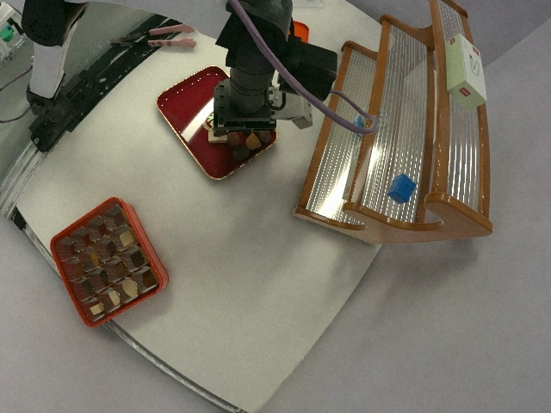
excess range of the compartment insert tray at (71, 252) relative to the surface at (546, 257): 246 mm
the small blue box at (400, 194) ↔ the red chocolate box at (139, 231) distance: 436 mm
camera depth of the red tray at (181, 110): 503 mm
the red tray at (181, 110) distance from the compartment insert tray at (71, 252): 375 mm
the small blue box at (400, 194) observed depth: 362 mm
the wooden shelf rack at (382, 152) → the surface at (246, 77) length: 245 mm
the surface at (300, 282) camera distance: 492 mm
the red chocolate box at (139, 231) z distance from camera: 416 mm
